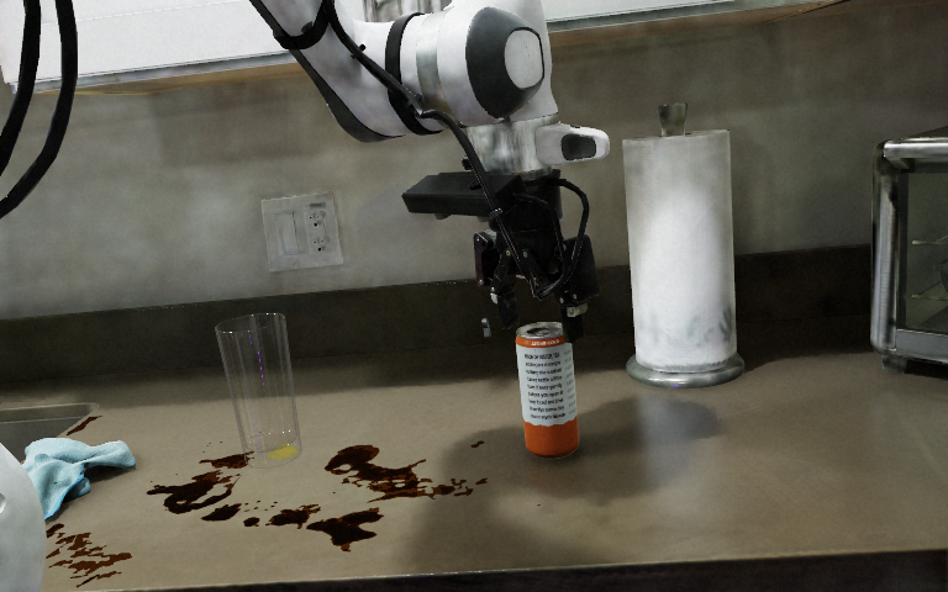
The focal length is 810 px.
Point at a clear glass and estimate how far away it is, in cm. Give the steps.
Position in the image: (256, 357)
Endpoints: (248, 315), (282, 464)
Size in pixels = √((282 − 248)² + (464 − 315)²) = 153 px
Actual size ≈ 17.2 cm
Distance from the camera = focal length × actual size / size in pixels = 810 × 17.2 / 153 = 91.1 cm
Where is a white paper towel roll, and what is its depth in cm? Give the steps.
Position in the image: (694, 202)
Endpoints: (675, 135), (690, 372)
Size in pixels = √((690 − 675)² + (372 − 135)²) = 237 px
Actual size ≈ 28.5 cm
Distance from the camera = focal length × actual size / size in pixels = 810 × 28.5 / 237 = 97.4 cm
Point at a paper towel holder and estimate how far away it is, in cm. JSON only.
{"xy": [686, 380], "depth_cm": 98.4}
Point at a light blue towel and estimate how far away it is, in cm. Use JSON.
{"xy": [52, 455], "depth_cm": 90.1}
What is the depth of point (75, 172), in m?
1.26
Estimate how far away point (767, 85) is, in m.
1.16
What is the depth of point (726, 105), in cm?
116.5
